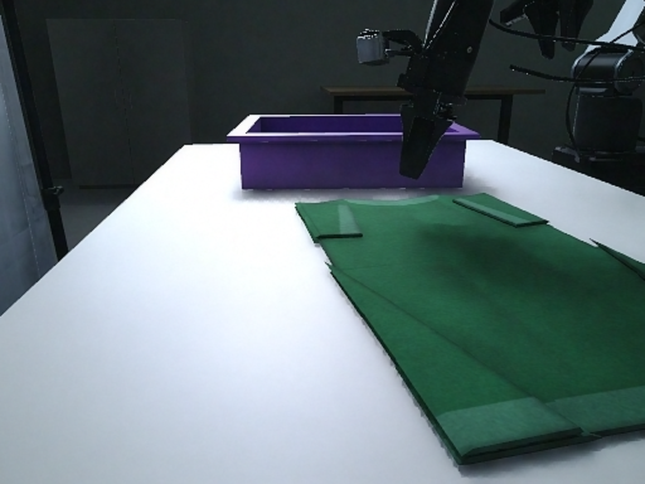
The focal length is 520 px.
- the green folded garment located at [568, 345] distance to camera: 0.328 m
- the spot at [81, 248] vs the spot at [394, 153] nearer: the spot at [81, 248]
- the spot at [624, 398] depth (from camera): 0.276 m
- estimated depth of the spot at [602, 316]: 0.364 m
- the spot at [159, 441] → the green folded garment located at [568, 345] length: 0.249 m
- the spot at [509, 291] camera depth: 0.404 m
